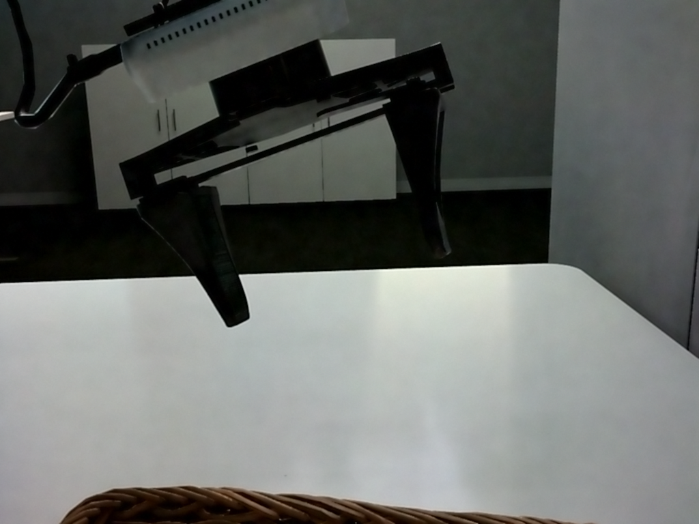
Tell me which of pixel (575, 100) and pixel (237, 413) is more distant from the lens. Pixel (575, 100)
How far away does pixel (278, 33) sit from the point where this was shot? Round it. Approximately 0.28 metres
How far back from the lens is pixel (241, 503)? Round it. Approximately 0.31 metres
